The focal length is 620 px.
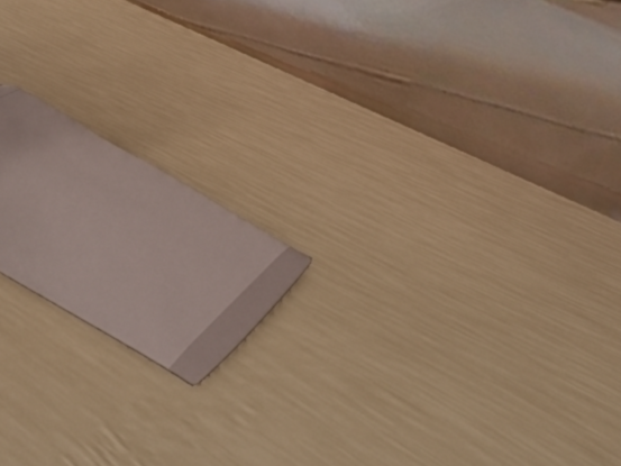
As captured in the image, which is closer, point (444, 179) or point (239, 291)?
point (239, 291)

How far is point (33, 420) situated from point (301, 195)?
15.4 centimetres

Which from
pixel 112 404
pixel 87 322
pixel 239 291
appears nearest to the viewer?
pixel 112 404

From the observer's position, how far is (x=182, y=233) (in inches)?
9.69

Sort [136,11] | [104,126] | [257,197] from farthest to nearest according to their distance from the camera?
[136,11]
[104,126]
[257,197]

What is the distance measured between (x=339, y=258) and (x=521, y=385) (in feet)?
0.282

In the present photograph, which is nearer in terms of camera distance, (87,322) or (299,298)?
(87,322)

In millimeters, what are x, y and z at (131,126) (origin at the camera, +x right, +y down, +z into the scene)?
(-92, -55, 320)

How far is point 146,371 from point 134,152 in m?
0.135

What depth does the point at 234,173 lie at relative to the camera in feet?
0.984

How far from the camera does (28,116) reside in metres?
0.274

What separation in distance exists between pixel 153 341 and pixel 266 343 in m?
0.038

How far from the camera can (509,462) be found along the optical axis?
19.3 centimetres

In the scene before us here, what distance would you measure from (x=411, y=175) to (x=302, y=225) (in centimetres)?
7.9

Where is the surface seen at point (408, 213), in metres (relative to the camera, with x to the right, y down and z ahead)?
(0.046, -0.009, 0.295)

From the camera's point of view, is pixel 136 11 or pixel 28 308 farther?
pixel 136 11

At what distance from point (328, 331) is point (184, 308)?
0.052 m

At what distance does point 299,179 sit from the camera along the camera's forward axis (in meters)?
0.305

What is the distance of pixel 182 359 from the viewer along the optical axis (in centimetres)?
20.4

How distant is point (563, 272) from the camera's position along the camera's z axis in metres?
0.277

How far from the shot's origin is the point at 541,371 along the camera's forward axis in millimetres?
226

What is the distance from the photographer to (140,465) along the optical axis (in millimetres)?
174

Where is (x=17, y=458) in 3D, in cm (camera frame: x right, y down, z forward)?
(-8.0, 6.2, 17.1)
